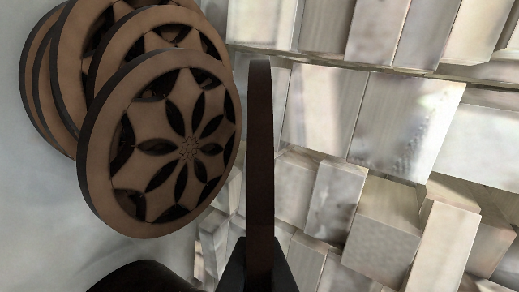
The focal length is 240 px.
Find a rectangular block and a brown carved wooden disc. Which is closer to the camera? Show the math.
Rectangular block: pixel (410, 134), depth ~ 18.6 cm
Brown carved wooden disc: pixel (263, 142), depth ~ 7.9 cm
Compare the depths: 7.9 < 18.6
Closer to the camera: brown carved wooden disc
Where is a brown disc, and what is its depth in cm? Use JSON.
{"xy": [62, 62], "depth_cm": 12.5}
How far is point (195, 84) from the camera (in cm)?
16.0
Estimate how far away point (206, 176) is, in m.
0.200
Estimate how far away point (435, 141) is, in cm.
17.9
